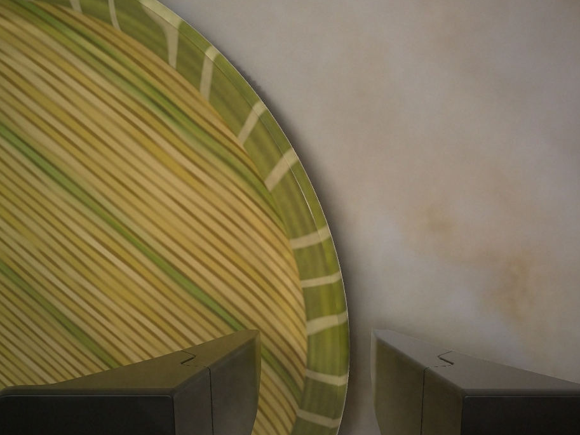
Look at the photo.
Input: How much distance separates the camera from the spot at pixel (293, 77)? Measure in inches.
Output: approximately 7.3 in
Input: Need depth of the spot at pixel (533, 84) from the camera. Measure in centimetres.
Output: approximately 16.4 cm
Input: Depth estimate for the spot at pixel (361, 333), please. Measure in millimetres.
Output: approximately 200 mm
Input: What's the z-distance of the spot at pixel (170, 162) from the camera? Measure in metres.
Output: approximately 0.198 m
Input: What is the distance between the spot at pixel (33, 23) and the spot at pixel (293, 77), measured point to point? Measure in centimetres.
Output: approximately 6.7 cm
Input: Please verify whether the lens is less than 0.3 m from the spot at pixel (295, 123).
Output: yes
